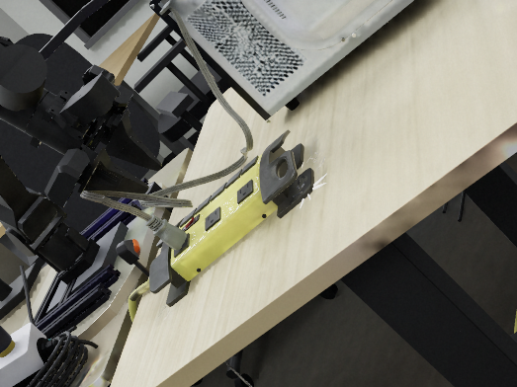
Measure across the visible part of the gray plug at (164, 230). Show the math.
True span ≈ 5.1 cm
Edges: (150, 219), (182, 243)
Span in the image = √((182 - 150)² + (243 - 219)²) = 40 px
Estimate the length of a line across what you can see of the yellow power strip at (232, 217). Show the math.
True span ≈ 25.6 cm
Edges: (149, 289), (303, 158)
Span in the image = √((303 - 149)² + (289 - 158)²) = 202 px
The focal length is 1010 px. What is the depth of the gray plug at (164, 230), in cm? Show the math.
Distance from the camera = focal length · true span / span in the image = 1010 · 5.1 / 40 = 128.8 cm
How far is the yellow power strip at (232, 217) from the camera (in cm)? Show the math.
Distance from the camera = focal length · true span / span in the image = 1010 · 25.6 / 202 = 128.0 cm
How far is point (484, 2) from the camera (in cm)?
121.3
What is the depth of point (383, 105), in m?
1.223
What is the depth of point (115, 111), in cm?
125.6
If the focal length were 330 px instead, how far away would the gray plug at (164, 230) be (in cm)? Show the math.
Distance from the camera = focal length · true span / span in the image = 330 · 5.1 / 40 = 42.1 cm
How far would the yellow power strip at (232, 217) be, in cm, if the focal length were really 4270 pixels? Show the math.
Distance from the camera = focal length · true span / span in the image = 4270 · 25.6 / 202 = 541.1 cm
